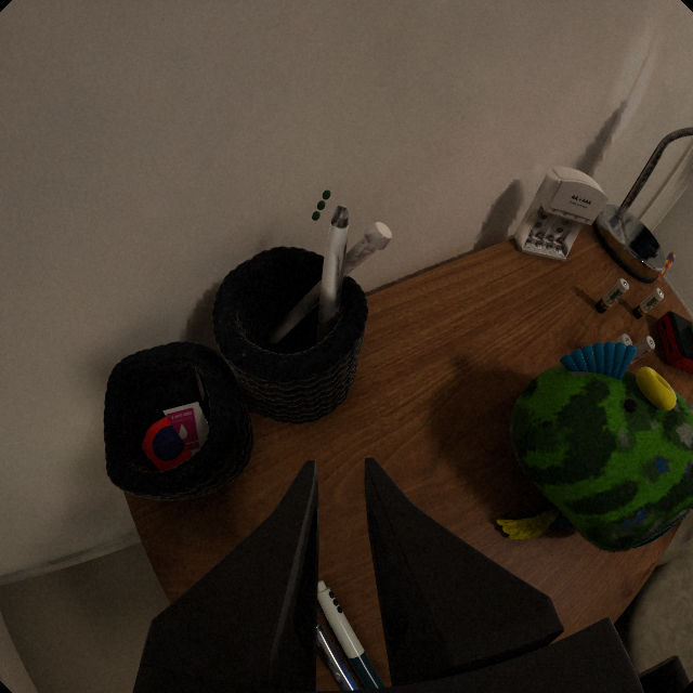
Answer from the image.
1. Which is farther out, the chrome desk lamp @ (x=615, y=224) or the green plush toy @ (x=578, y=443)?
the chrome desk lamp
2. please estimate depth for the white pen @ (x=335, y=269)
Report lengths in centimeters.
15 cm
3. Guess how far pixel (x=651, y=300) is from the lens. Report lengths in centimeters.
27 cm
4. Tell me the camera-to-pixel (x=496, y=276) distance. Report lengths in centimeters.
31 cm
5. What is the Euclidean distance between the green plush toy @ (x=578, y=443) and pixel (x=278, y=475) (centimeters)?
19 cm
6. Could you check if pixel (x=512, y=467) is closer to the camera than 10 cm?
no
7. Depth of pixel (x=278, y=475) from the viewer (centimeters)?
21 cm
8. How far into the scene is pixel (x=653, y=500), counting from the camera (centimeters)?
11 cm
